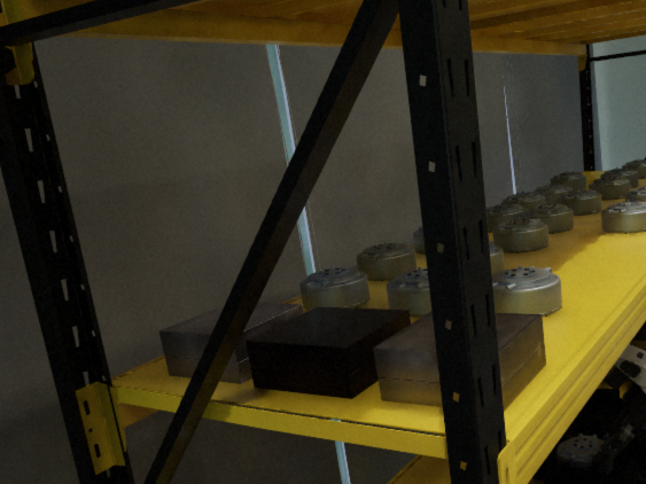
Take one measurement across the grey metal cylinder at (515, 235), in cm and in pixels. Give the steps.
Actual size ~ 9.2 cm
Edge pixels: (493, 235), (548, 235)
Size in the image = 548 - 493 = 55 px
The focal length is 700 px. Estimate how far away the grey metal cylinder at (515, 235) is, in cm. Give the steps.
Depth = focal length * actual size / size in the image = 700 * 9.2 / 55 = 117.1 cm
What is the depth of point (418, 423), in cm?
57.1
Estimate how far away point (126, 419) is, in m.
0.76
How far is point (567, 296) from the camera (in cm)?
88.4
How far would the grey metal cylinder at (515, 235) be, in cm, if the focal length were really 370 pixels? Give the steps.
Depth = focal length * actual size / size in the image = 370 * 9.2 / 55 = 61.9 cm
